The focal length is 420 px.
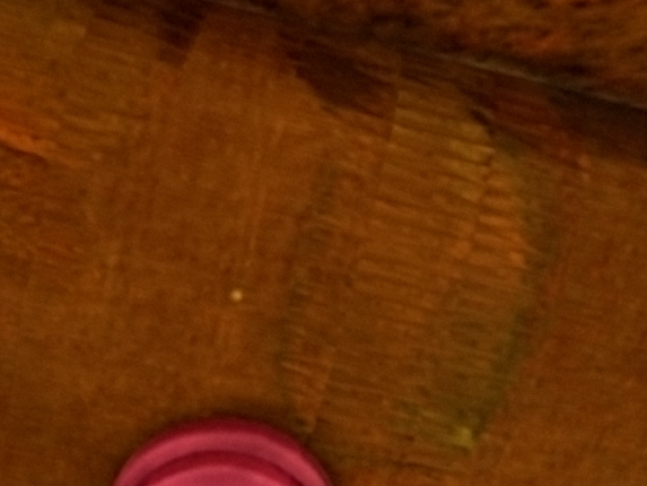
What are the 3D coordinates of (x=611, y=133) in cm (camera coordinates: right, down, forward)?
(11.1, -4.2, 20.2)

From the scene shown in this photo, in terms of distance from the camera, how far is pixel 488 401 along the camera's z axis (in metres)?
0.181

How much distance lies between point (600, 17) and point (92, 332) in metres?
0.208

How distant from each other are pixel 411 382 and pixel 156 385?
102 millimetres

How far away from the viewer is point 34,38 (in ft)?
0.483

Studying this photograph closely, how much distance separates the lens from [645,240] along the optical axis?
197mm

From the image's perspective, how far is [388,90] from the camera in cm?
17.7

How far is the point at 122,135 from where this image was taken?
0.151 m

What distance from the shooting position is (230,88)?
0.527 ft

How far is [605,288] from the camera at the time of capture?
0.191 meters

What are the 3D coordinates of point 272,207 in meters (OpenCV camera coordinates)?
(-0.024, -0.012, 0.161)

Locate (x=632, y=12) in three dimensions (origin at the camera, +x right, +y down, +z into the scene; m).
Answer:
(0.090, -0.069, 0.157)

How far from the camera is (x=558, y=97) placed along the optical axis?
8.05 inches

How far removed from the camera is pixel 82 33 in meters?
0.152
